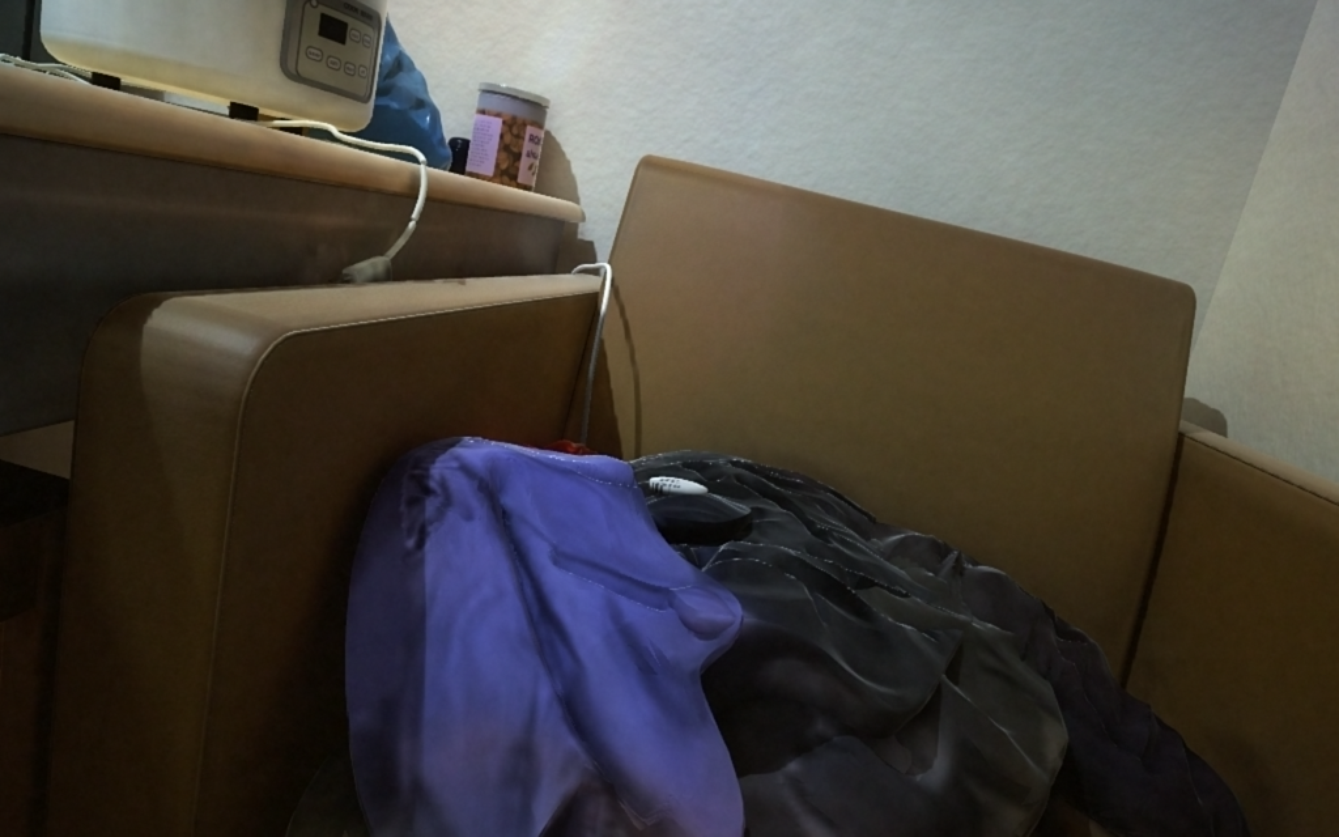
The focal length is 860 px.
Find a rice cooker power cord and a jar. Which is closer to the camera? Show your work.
Rice cooker power cord: pixel (369, 271), depth ≈ 56.2 cm
Jar: pixel (519, 140), depth ≈ 103.4 cm
Compare the depths: 56.2 < 103.4
Closer: rice cooker power cord
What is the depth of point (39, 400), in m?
0.364
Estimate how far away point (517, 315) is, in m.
0.633
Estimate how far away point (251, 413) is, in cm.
33.8
